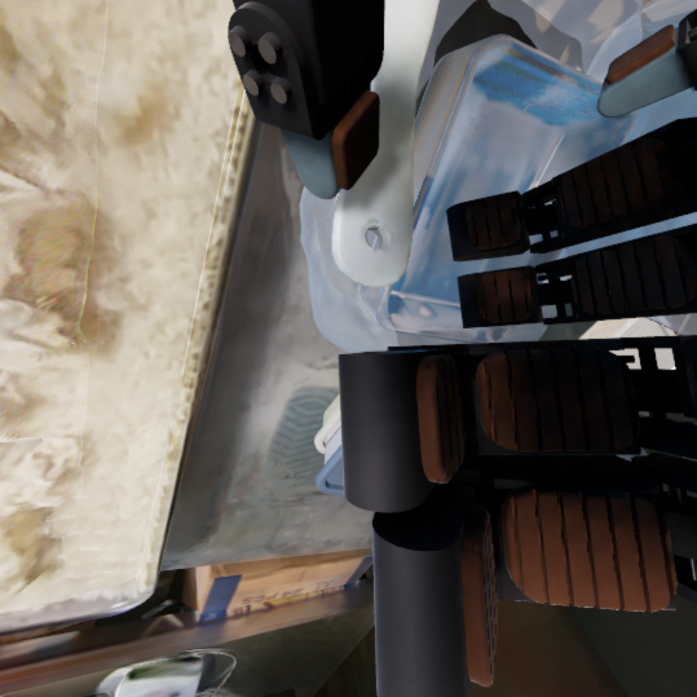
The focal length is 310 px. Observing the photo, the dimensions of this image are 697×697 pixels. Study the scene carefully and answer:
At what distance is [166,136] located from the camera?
10.4 cm

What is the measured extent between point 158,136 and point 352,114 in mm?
86

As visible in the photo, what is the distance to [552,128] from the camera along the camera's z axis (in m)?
0.176

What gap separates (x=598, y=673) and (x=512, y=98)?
89.0 cm

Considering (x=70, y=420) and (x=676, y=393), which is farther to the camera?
(x=70, y=420)

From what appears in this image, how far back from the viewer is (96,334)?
0.467ft

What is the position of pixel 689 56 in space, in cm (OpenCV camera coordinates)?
(11.1, -9.8, 9.6)

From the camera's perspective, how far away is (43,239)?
0.099 metres

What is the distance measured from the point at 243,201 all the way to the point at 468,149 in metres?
0.135

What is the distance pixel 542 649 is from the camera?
637 millimetres

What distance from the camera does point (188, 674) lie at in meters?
0.404

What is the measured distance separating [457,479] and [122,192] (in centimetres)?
14.8

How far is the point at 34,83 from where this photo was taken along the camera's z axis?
8.1 cm

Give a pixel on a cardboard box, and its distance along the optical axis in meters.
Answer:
(226,583), 0.403 meters

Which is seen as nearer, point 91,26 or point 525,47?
point 91,26

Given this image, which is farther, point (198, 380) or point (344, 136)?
point (198, 380)

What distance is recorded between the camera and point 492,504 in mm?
68

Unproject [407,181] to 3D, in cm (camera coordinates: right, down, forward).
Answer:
(2.1, -6.3, 10.7)
